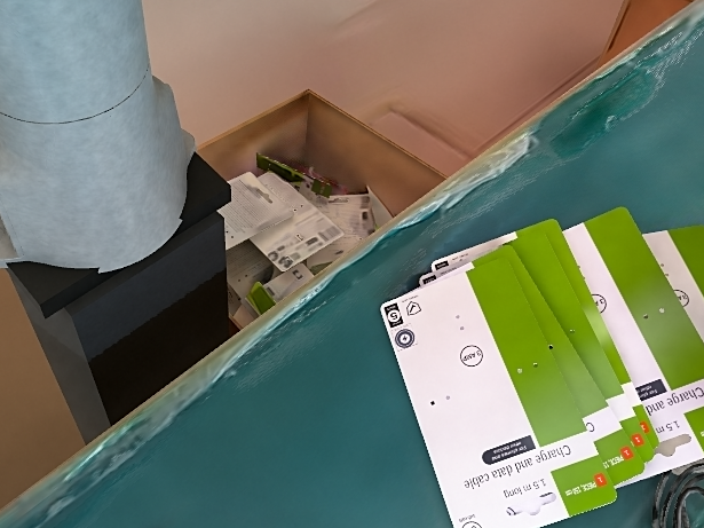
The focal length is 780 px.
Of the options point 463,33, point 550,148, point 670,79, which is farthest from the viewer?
point 463,33

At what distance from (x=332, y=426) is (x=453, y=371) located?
92 millimetres

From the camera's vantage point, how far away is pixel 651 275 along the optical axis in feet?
1.798

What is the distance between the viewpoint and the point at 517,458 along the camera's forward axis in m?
0.511

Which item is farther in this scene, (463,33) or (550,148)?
(463,33)

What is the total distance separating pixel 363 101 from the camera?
5.721ft

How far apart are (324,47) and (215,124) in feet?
1.173

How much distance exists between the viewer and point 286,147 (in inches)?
44.46

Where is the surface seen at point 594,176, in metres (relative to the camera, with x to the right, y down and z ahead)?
(0.211, -0.076, 0.686)

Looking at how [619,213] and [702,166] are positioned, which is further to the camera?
[702,166]

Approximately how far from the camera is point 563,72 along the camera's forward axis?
6.119 feet

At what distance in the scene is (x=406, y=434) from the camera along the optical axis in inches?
21.09

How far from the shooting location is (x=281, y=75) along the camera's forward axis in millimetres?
1765

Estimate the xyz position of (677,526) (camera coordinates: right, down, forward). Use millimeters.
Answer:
(189, 152, 474)

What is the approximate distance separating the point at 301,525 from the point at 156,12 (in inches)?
63.69

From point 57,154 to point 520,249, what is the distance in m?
0.332

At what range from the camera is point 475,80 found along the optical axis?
181.9 cm
